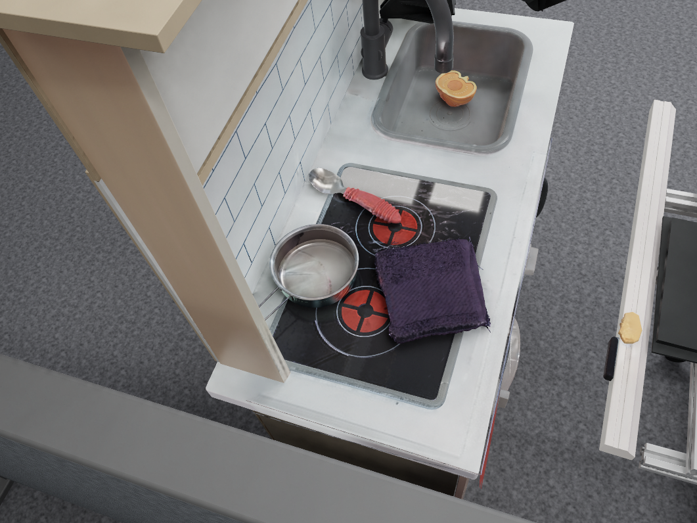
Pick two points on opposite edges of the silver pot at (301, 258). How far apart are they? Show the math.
Actual span ≈ 9.5 cm
Edges: (271, 276), (358, 255)
Span in the image = sqrt((358 - 271)^2 + (276 - 255)^2) = 89 px
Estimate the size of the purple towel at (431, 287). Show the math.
Actual span ≈ 10.4 cm
Edges: (383, 294), (480, 281)
Span in the image = sqrt((480 - 383)^2 + (294 - 281)^2) = 98 px
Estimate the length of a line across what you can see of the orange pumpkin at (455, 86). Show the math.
Actual span ≈ 4.8 cm
Edges: (443, 99), (466, 76)
Span in the image = sqrt((466 - 443)^2 + (99 - 76)^2) = 33 px
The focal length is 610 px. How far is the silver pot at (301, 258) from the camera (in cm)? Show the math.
Distance = focal length * actual span / span in the image = 610 * 9.5 / 89 = 65.1 cm
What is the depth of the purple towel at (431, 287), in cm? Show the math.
Distance = focal length * actual span / span in the image = 610 * 10.4 / 98 = 64.7 cm
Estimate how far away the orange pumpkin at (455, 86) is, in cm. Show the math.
Distance = focal length * actual span / span in the image = 610 * 4.8 / 33 = 88.7 cm
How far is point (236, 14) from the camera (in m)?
0.390
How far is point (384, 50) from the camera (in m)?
0.823
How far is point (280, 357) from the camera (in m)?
0.584
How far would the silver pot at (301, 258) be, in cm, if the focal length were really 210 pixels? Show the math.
Distance = focal length * actual span / span in the image = 210 * 9.5 / 89 = 22.4 cm
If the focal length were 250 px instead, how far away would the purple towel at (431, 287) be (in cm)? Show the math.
Distance = focal length * actual span / span in the image = 250 * 10.4 / 98 = 26.5 cm
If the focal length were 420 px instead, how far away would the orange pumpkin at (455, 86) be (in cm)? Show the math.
Distance = focal length * actual span / span in the image = 420 * 4.8 / 33 = 61.1 cm
